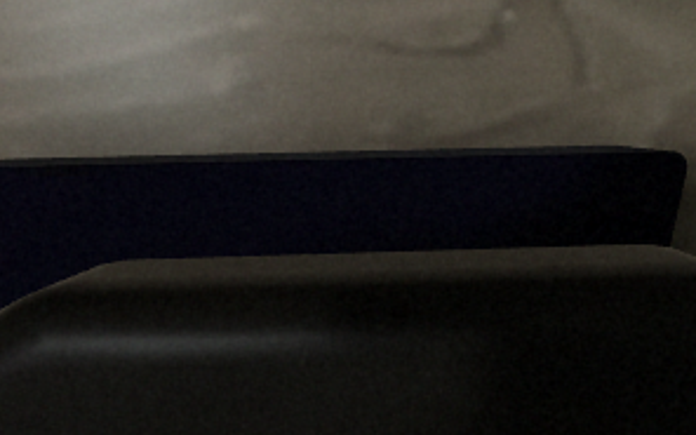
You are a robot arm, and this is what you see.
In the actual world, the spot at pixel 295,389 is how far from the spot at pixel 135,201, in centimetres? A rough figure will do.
Around 11 centimetres.
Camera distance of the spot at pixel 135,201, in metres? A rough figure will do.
Close to 0.17 metres.
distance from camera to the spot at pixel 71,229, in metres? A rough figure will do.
I'd estimate 0.17 metres.
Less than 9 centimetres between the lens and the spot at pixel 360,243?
no
